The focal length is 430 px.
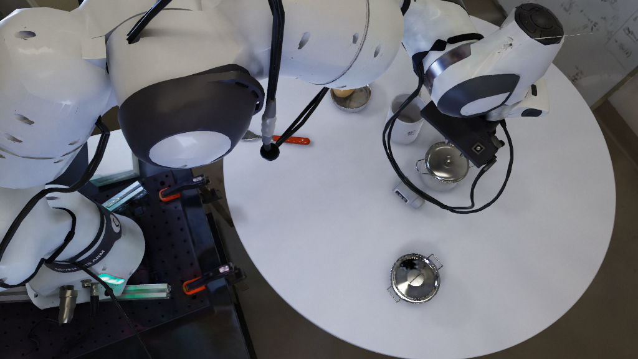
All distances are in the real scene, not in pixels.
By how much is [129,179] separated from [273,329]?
85.6cm

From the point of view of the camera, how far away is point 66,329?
32.08 inches

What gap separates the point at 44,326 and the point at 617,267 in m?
1.859

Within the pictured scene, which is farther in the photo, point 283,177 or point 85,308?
point 283,177

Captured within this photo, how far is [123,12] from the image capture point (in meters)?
0.351

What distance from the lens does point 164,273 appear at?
0.856m

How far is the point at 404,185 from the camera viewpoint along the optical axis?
944 millimetres

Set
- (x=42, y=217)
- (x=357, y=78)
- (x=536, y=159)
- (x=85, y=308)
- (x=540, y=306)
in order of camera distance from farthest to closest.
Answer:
(x=536, y=159) → (x=540, y=306) → (x=85, y=308) → (x=42, y=217) → (x=357, y=78)

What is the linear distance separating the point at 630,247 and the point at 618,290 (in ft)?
0.620

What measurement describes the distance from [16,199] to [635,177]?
2.117m

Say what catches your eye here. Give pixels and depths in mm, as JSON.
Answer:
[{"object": "steel pot lid", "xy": [418, 288], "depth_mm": 863}]

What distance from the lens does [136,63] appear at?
0.338m

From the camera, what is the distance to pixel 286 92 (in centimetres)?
108.6

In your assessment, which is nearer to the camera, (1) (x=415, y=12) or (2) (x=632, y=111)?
(1) (x=415, y=12)

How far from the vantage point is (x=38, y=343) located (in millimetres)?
802

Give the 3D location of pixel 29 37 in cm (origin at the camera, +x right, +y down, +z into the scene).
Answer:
(-22.4, -10.9, 33.5)

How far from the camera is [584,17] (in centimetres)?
175.9

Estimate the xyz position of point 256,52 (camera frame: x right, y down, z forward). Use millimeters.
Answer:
(-52, -105, 360)
